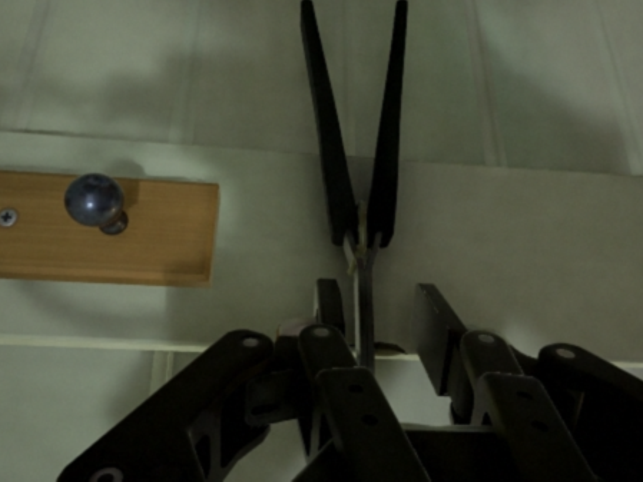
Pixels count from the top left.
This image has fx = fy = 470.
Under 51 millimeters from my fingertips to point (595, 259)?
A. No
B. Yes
A.
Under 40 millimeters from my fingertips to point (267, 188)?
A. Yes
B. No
B.
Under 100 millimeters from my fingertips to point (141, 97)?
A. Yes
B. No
B.
